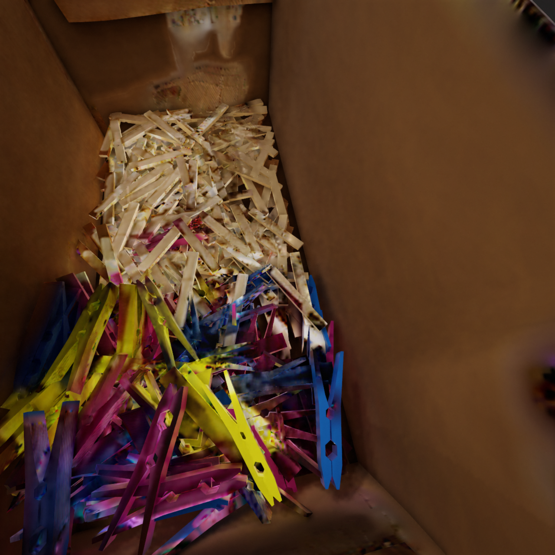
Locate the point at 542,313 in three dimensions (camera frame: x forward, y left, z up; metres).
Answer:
(0.090, -0.089, -0.012)

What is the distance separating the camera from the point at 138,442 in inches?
7.17

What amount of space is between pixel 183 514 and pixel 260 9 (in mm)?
503

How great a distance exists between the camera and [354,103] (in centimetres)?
18.1

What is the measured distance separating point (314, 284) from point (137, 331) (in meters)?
0.17

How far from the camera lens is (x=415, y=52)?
0.13 m

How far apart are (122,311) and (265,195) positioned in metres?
0.21

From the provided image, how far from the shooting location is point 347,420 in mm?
259

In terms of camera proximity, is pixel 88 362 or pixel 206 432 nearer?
pixel 206 432

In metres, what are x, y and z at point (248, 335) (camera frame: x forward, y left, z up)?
(0.235, 0.026, -0.051)

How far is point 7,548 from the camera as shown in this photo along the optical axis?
0.16m

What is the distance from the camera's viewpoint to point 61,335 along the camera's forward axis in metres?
0.21

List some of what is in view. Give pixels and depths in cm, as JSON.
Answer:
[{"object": "dark blue peg", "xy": [44, 483], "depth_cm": 15.3}, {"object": "magenta peg", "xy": [155, 438], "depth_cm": 16.5}, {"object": "yellow peg", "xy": [99, 315], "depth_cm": 20.8}]

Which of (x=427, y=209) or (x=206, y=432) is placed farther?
(x=206, y=432)

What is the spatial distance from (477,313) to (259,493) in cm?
18.8

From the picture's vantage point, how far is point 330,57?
8.23 inches

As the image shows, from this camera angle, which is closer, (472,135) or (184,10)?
(472,135)

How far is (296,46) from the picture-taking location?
27.6 cm
